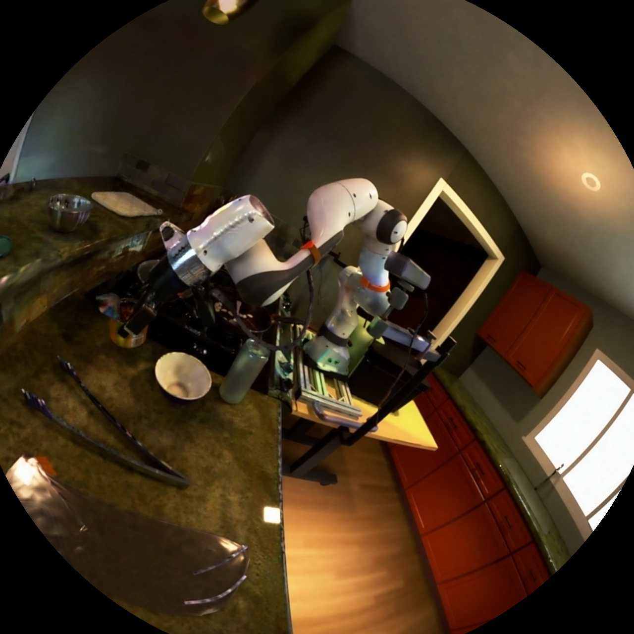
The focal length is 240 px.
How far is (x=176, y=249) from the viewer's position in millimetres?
330

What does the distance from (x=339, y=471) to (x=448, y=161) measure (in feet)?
7.958

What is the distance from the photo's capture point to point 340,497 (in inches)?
53.53

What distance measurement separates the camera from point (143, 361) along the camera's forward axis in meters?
0.417

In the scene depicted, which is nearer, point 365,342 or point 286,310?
point 365,342

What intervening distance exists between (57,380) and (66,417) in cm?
7.8

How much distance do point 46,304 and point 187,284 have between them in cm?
38.8

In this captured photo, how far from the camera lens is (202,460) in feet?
1.101

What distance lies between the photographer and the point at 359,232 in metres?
1.496

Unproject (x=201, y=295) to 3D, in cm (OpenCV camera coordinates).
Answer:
(-20.1, -3.8, 38.7)

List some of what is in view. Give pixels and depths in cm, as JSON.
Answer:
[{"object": "stove grate", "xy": [183, 320], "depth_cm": 55.9}, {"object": "cylindrical container", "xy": [238, 377], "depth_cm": 45.1}, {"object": "plastic bag", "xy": [221, 573], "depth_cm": 17.7}, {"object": "steel mixing bowl", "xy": [67, 214], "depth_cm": 24.4}]

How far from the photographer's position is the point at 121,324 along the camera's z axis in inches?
13.18

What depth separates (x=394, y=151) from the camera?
125.6cm

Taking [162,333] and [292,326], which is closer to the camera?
[162,333]

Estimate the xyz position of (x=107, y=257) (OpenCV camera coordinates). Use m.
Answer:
(-0.597, -0.168, 0.488)

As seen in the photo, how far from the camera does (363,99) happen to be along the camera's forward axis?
42.21 inches

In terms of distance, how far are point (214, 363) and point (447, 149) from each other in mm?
1892

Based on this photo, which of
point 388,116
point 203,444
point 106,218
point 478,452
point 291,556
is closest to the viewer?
point 203,444
